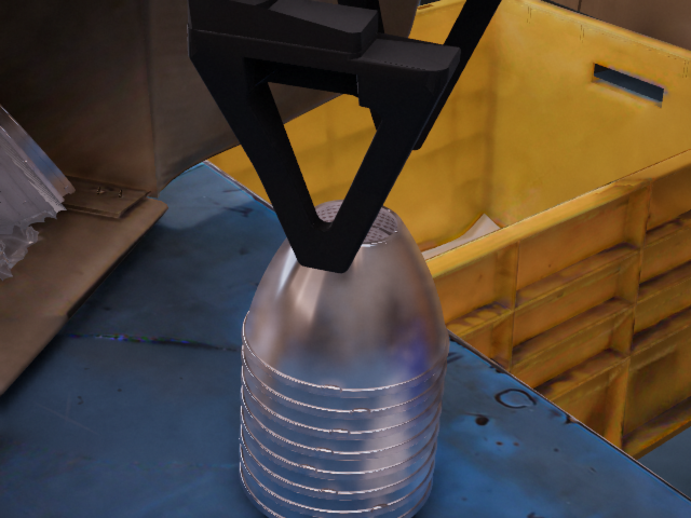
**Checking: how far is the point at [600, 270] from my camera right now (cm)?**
91.7

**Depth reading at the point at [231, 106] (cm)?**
31.5

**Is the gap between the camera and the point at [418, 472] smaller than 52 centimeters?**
Yes

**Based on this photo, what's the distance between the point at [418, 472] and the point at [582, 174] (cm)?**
91.5

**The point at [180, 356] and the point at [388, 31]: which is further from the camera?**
point at [388, 31]

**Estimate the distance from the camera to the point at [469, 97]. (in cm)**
134.1

